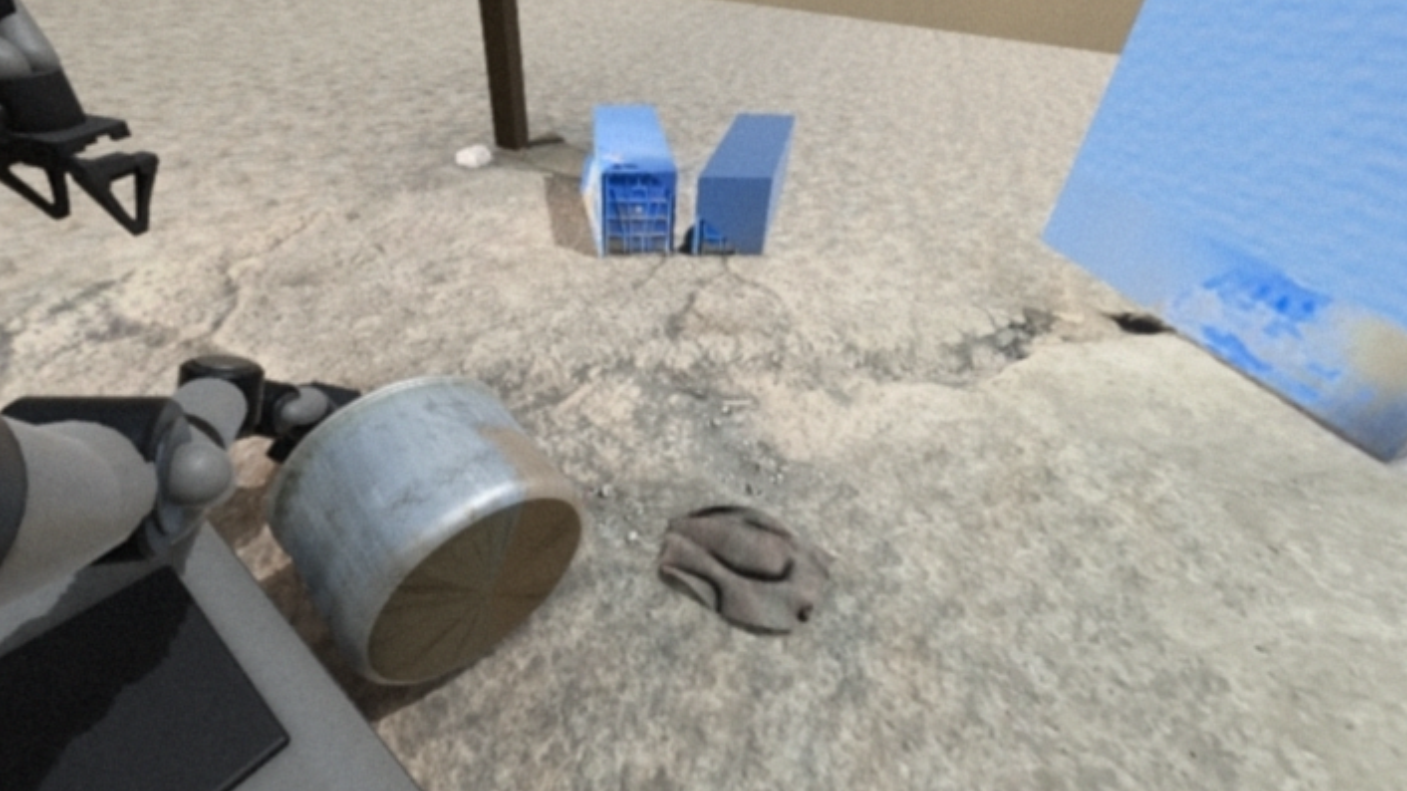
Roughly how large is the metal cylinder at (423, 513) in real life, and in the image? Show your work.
Physical size ≈ 27.8 cm
Endpoints: (355, 400), (500, 641)
Size in the image = √((500 - 355)² + (641 - 400)²) = 281 px
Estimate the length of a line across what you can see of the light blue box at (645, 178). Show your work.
Physical size ≈ 16.4 cm
Endpoints: (596, 181), (677, 177)
Size in the image = √((677 - 596)² + (181 - 177)²) = 81 px
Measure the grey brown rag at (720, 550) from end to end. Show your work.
Physical size ≈ 19.8 cm
Endpoints: (667, 520), (812, 604)
Size in the image = √((812 - 667)² + (604 - 520)²) = 168 px
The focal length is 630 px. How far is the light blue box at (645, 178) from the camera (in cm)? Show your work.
Depth = focal length · physical size / size in the image = 630 · 16.4 / 81 = 127.6 cm
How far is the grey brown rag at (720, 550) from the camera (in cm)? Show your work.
Depth = focal length · physical size / size in the image = 630 · 19.8 / 168 = 74.2 cm
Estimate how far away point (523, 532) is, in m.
0.576
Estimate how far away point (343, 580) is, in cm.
51.0
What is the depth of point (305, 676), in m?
0.457
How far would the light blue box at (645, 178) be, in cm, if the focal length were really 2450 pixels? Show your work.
Depth = focal length · physical size / size in the image = 2450 · 16.4 / 81 = 496.0 cm
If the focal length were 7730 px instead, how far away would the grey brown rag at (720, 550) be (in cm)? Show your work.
Depth = focal length · physical size / size in the image = 7730 · 19.8 / 168 = 911.0 cm
